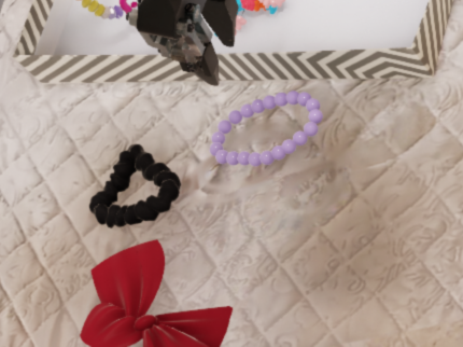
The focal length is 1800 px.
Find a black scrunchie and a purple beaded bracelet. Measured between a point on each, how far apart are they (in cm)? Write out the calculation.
Black scrunchie: pixel (151, 169), depth ≈ 123.7 cm
Purple beaded bracelet: pixel (216, 141), depth ≈ 122.9 cm
Difference across the image ≈ 4.9 cm
Depth difference = 123.7 - 122.9 = 0.8 cm
Straight-line distance = √(difference across the image² + depth difference²) = √(4.9² + 0.8²) = 5.0 cm
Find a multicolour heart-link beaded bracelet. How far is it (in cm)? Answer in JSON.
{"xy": [103, 14], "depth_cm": 130.9}
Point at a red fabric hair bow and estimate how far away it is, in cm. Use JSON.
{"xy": [128, 295], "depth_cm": 117.1}
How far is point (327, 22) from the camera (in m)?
1.243
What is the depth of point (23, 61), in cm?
133.6
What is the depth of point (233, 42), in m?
1.171
